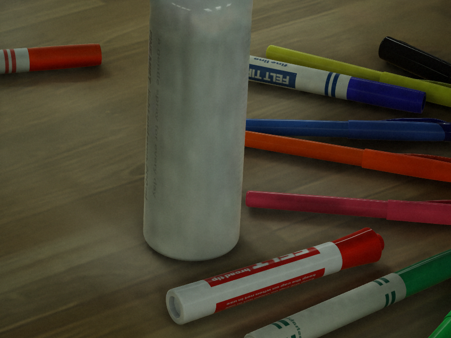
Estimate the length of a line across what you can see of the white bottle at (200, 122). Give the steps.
Physical size ~ 4.9 cm
Opposite edges: (146, 121), (245, 124)
Size in the image = sqrt((245 - 146)**2 + (124 - 121)**2) = 99 px
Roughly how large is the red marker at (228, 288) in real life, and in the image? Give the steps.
Physical size ~ 9.3 cm
Opposite edges: (167, 309), (340, 252)
Size in the image = sqrt((340 - 167)**2 + (309 - 252)**2) = 182 px
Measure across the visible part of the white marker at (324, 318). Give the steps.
Physical size ~ 1.4 cm
Opposite edges: (318, 304), (330, 332)
Size in the image = sqrt((330 - 318)**2 + (332 - 304)**2) = 30 px
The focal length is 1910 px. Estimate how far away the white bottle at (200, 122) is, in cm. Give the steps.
Depth = focal length * physical size / size in the image = 1910 * 4.9 / 99 = 94.5 cm
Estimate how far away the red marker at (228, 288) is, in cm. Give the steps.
Depth = focal length * physical size / size in the image = 1910 * 9.3 / 182 = 97.6 cm
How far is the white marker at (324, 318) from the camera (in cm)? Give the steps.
Depth = focal length * physical size / size in the image = 1910 * 1.4 / 30 = 89.1 cm
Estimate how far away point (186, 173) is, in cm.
93.2
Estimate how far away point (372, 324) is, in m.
0.923
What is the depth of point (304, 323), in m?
0.896
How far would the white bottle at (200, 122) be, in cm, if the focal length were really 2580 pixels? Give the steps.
Depth = focal length * physical size / size in the image = 2580 * 4.9 / 99 = 127.7 cm
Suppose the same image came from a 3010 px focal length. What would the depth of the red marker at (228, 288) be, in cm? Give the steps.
Depth = focal length * physical size / size in the image = 3010 * 9.3 / 182 = 153.8 cm
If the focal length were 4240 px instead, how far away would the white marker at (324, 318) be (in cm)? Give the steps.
Depth = focal length * physical size / size in the image = 4240 * 1.4 / 30 = 197.9 cm
